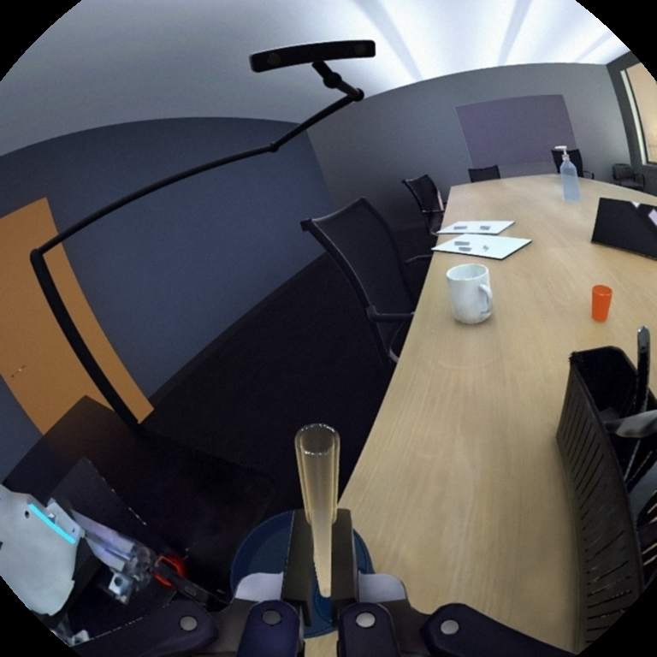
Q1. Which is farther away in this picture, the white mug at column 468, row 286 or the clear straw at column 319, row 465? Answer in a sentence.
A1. Of the white mug at column 468, row 286 and the clear straw at column 319, row 465, the more remote from the camera is the white mug.

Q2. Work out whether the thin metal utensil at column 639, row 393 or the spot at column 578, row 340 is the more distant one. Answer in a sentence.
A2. Comparing the spot at column 578, row 340 and the thin metal utensil at column 639, row 393, the more distant object is the spot at column 578, row 340.

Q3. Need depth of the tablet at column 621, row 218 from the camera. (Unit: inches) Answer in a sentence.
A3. By my estimate, the tablet at column 621, row 218 is 17.8 inches from the camera.

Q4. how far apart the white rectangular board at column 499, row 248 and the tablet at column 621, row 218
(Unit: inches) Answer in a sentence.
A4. Measured in 3D, the distance from the white rectangular board at column 499, row 248 to the tablet at column 621, row 218 is 17.1 inches.

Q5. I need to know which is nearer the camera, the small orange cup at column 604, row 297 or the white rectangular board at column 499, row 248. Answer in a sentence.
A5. Of the small orange cup at column 604, row 297 and the white rectangular board at column 499, row 248, the one in front from the camera's view is the small orange cup.

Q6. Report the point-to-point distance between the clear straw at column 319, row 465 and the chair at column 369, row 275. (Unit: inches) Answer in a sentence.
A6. The distance separating the clear straw at column 319, row 465 and the chair at column 369, row 275 is roughly 37.3 inches.

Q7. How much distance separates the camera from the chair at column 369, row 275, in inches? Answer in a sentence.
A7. Looking through the camera, the chair at column 369, row 275 is about 38.1 inches away.

